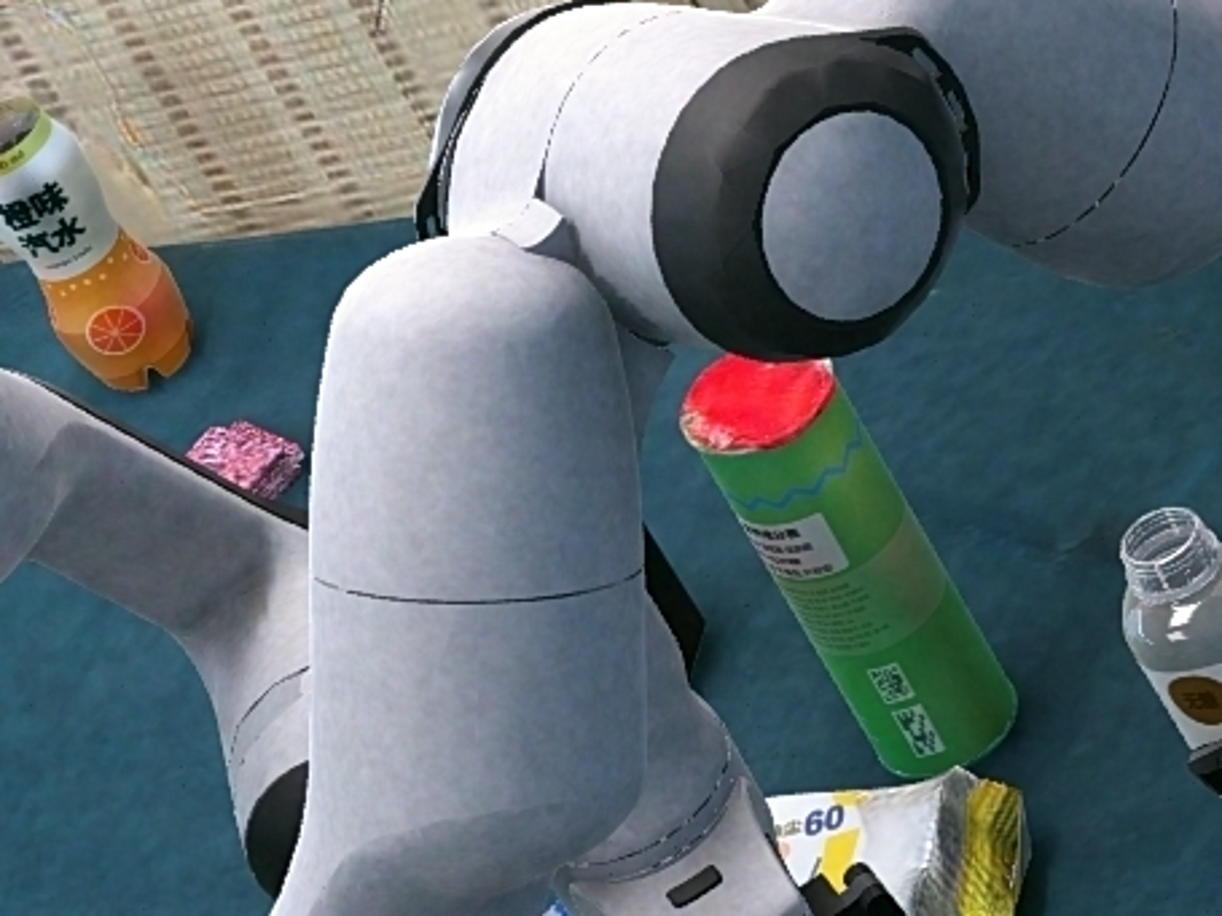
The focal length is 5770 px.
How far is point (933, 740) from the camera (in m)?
2.481
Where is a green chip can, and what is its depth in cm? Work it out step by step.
Location: (884, 570)
Edge pixels: (795, 616), (929, 542)
Apparent size = sqrt((929 - 795)^2 + (616 - 542)^2) = 153 px
True size ≈ 6.5 cm
Distance = focal length * true size / apparent size = 5770 * 6.5 / 153 = 245.1 cm
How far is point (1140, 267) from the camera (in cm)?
196.5
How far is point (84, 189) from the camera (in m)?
2.946
